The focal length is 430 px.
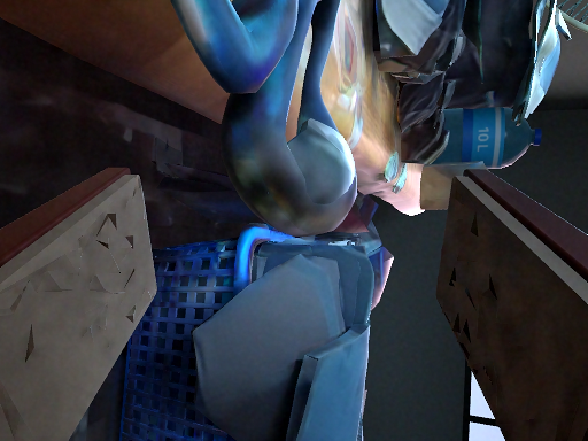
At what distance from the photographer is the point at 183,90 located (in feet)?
0.57

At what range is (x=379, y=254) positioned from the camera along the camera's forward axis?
1598mm

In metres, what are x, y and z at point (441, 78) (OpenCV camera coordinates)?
(0.182, -0.175, 0.530)

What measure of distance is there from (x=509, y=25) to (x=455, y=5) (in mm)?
198

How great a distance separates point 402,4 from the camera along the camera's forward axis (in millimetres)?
325

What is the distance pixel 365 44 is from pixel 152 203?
105.4 cm

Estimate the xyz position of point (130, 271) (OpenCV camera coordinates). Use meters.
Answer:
(-0.025, 0.008, 0.065)

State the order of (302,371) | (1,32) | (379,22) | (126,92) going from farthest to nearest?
(126,92), (1,32), (302,371), (379,22)

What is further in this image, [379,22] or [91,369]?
[379,22]

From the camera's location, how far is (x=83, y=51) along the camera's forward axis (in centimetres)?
13.0

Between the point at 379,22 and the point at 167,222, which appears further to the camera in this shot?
the point at 167,222

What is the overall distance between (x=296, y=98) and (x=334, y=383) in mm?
269

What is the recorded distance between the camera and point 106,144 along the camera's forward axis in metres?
1.09

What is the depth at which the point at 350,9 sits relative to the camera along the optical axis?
30.2 cm

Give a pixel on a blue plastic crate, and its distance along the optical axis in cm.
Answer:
(252,241), 45.9 cm

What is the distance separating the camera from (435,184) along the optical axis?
1223 millimetres

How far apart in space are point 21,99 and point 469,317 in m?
1.03

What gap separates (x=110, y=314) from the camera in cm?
5.9
